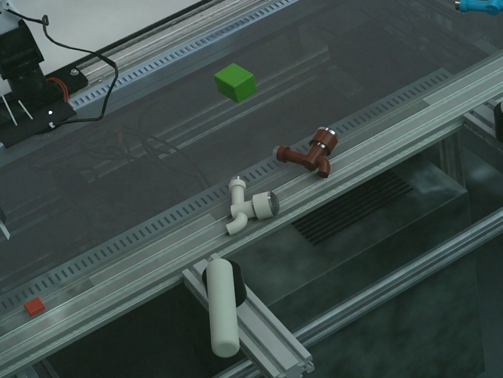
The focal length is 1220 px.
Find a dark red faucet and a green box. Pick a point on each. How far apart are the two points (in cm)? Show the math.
Dark red faucet: pixel (323, 145), depth ≈ 188.7 cm
Green box: pixel (229, 78), depth ≈ 205.9 cm
Offset in the image plane ≈ 19.2 cm
Depth offset = 205.9 − 188.7 = 17.2 cm
Distance = √(offset in the image plane² + depth offset²) = √(19.2² + 17.2²) = 25.8 cm
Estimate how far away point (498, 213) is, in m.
2.253
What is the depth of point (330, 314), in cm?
214.9
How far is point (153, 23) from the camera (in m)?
2.311
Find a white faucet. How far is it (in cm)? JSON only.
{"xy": [262, 202], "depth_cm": 181.2}
